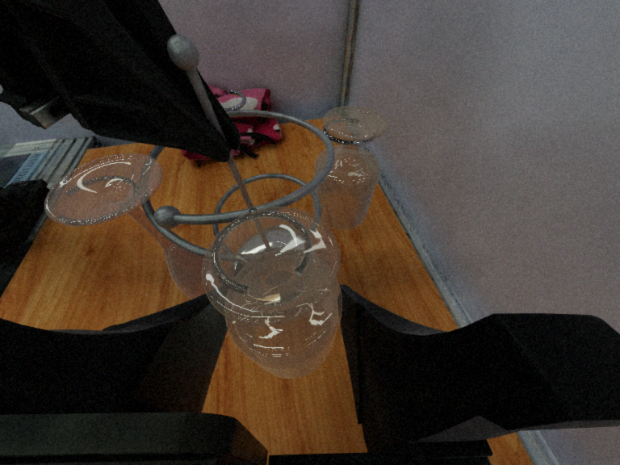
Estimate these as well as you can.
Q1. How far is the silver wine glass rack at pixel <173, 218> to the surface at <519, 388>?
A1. 13.4 centimetres.

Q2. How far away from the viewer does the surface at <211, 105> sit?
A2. 12.9 centimetres.

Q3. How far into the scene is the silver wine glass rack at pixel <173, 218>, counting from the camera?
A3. 11.2 centimetres.

